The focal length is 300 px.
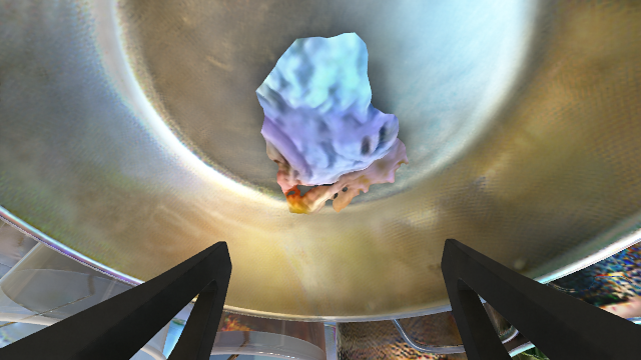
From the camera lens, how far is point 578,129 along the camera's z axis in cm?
16.1

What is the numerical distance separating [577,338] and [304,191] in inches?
7.86

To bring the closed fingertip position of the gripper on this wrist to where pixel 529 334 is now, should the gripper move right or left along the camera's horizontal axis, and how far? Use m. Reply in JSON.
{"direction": "right", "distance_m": 0.041}

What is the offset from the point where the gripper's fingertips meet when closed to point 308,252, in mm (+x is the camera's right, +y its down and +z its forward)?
(-15, 32, 133)

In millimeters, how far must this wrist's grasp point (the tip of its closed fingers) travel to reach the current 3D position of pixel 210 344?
52

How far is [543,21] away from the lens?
14.9 centimetres

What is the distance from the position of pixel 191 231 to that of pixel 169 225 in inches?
0.62

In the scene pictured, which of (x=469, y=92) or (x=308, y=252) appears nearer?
(x=469, y=92)

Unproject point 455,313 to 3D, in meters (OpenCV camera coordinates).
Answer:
(0.046, 0.046, 0.102)

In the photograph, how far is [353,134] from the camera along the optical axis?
167 millimetres

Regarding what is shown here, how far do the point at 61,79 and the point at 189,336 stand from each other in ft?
0.47

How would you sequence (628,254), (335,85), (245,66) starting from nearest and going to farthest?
(335,85) < (245,66) < (628,254)

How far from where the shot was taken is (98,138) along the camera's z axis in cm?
17.3

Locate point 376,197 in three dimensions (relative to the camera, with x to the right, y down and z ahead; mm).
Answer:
(46, 14, 243)

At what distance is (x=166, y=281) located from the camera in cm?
7.9

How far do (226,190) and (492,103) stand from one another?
0.636 feet

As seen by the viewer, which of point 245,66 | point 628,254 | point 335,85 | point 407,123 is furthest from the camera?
point 628,254

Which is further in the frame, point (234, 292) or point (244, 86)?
point (234, 292)

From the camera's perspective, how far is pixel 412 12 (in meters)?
0.15

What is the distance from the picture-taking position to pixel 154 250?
0.675 ft

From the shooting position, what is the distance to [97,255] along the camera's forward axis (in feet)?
0.60

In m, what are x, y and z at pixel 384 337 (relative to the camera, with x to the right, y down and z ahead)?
(0.060, 0.149, 0.281)

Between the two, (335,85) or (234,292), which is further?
(234,292)

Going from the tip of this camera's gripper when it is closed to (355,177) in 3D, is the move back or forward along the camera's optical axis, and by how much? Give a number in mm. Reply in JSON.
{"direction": "forward", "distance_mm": 102}

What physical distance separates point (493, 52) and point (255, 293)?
228 millimetres

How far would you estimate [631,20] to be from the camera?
0.13m

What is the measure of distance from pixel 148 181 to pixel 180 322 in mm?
366
